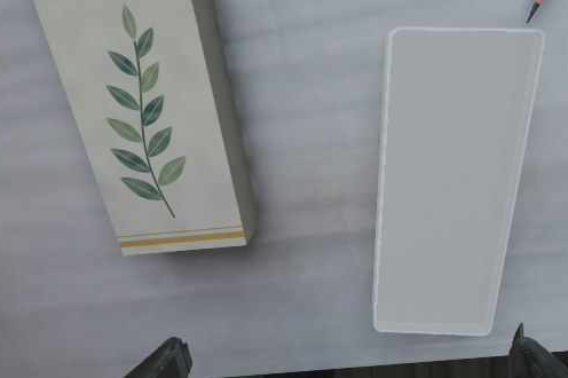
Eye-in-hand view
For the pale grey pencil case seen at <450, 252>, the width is 2.7 inches.
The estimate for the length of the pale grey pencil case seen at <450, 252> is 6.5 inches.
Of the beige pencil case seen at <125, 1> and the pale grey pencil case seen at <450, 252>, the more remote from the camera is the pale grey pencil case.
